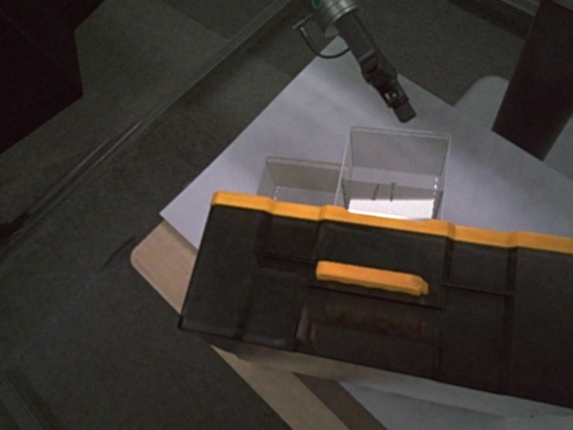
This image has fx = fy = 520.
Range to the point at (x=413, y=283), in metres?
0.47m

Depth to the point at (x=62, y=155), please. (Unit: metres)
1.99m

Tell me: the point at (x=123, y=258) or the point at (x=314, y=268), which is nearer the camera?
the point at (x=314, y=268)

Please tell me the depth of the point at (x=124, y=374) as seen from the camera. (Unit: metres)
1.62m

